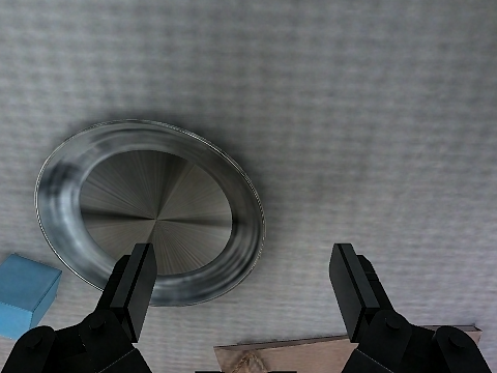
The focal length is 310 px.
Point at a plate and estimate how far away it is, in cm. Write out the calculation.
Location: (123, 202)
Edges: (37, 177), (262, 247)
Apparent span = √((262 - 37)² + (247 - 177)²) = 236 px
Actual span ≈ 13.6 cm
Depth = focal length · actual span / apparent span = 310 · 13.6 / 236 = 17.9 cm
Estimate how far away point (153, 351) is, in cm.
27.1
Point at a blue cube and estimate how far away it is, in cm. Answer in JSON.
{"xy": [0, 311], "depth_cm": 19.3}
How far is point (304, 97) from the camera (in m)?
0.157
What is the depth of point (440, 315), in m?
0.235
